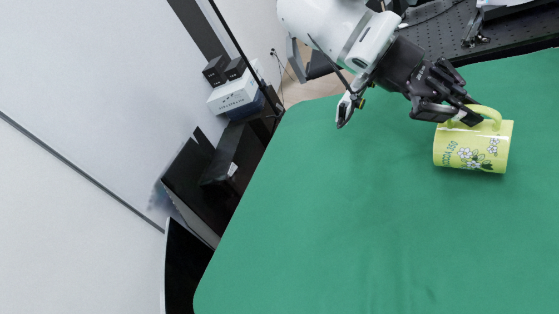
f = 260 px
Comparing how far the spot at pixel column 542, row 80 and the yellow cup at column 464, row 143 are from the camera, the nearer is the yellow cup at column 464, row 143.
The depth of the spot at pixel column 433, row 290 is 362 millimetres.
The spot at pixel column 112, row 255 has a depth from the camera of 1071 millimetres.
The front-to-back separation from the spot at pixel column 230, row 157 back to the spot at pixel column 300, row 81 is 311 millimetres.
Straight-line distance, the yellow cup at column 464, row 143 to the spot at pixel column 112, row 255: 1261 millimetres.
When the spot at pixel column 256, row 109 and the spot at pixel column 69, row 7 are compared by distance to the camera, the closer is the spot at pixel column 69, row 7.
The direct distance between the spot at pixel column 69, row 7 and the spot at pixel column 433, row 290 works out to 1594 millimetres.
